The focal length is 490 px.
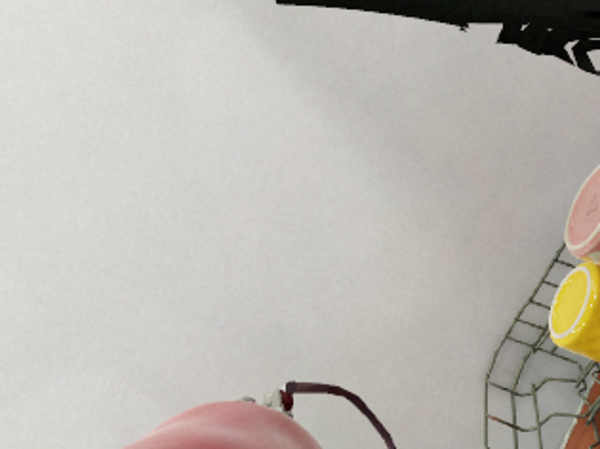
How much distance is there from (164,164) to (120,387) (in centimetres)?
33.3

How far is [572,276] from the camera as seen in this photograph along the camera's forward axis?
1.474ft

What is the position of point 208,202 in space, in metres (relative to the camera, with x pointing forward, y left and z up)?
(0.678, 0.123, 0.024)

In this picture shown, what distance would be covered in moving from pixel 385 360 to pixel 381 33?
0.41m

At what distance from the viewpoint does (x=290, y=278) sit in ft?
2.16

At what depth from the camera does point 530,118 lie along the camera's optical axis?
1.954 ft

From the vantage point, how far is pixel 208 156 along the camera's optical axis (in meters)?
0.68

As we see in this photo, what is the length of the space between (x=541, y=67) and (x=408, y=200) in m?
0.22

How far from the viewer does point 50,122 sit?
719 millimetres

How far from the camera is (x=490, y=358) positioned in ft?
2.01

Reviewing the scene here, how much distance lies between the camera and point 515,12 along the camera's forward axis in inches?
0.64

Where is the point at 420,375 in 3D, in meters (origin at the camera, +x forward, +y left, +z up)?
(0.631, -0.159, -0.205)

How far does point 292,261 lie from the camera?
658 millimetres

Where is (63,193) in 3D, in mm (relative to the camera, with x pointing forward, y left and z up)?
(721, 334, 38)

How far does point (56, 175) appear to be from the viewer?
0.72m
